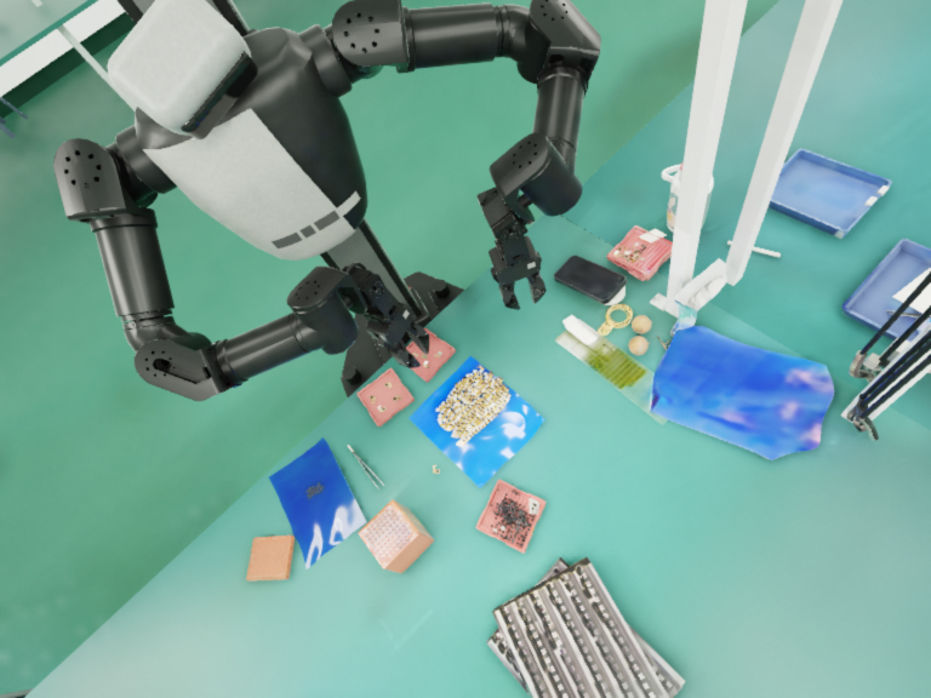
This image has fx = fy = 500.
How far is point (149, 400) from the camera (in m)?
2.322
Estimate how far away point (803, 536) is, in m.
0.814
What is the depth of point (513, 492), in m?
0.958
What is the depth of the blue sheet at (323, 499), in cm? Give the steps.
Real size ≈ 14.7 cm
Edges: (287, 516), (349, 487)
Size in the image = √((349 - 287)² + (516 - 487)²) = 68 px
Depth = focal length × real size / size in the image = 500 × 14.7 / 68 = 108.1 cm
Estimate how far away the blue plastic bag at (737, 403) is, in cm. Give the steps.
Real size ≈ 19.0 cm
Edges: (726, 440), (756, 347)
Size in the image = √((756 - 726)² + (440 - 347)²) = 98 px
Depth = focal length × real size / size in the image = 500 × 19.0 / 98 = 96.9 cm
